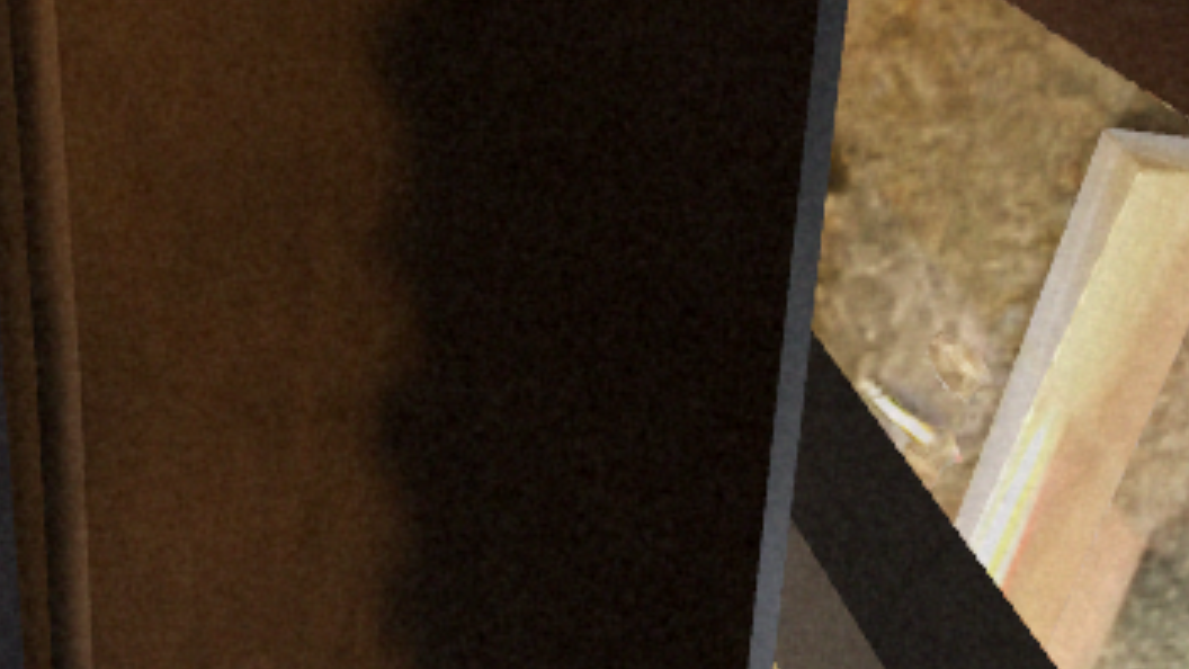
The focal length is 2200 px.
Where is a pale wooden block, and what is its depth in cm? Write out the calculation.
Pixel: (1106, 299)
Edge pixels: (1021, 344), (1154, 404)
Size in the image = sqrt((1154 - 1021)**2 + (404 - 344)**2) = 146 px
Real size ~ 6.8 cm
Distance from the camera = focal length * real size / size in the image = 2200 * 6.8 / 146 = 102.5 cm
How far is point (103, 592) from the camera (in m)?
0.054
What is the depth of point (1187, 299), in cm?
103.5
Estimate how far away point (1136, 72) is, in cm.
70.5
